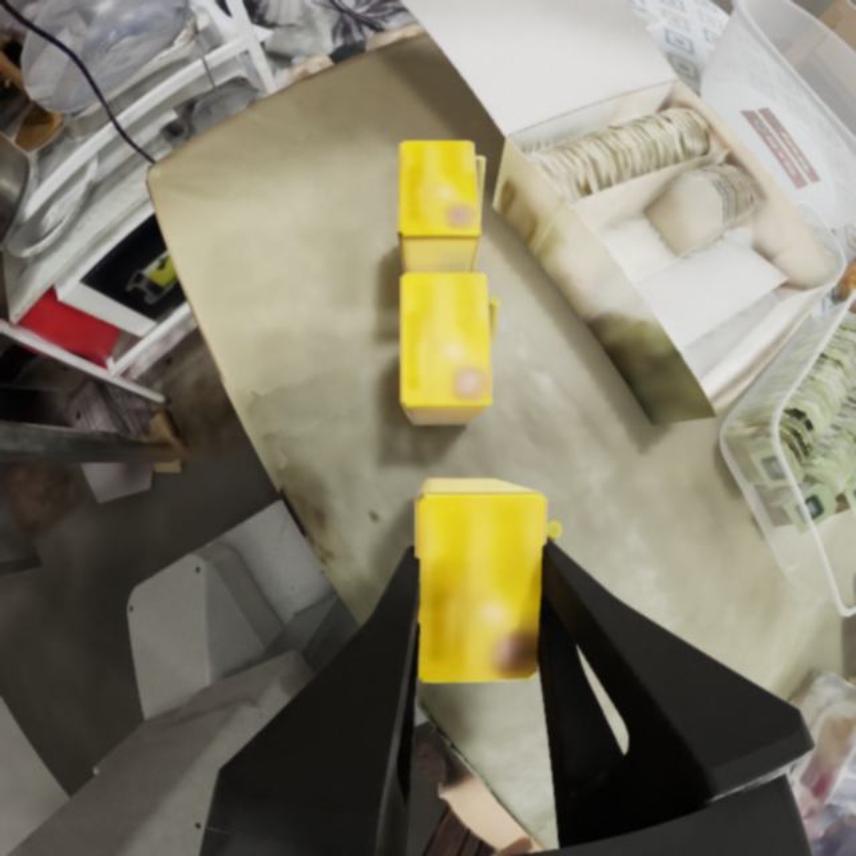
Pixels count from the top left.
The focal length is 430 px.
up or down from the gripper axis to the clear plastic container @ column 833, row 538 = down
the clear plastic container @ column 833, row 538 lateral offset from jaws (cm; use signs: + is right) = 28.8
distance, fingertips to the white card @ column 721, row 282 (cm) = 23.3
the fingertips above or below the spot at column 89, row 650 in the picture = above
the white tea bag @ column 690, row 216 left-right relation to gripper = right
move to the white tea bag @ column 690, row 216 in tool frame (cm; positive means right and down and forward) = (14.6, -9.3, 16.4)
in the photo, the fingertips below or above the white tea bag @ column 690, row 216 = below
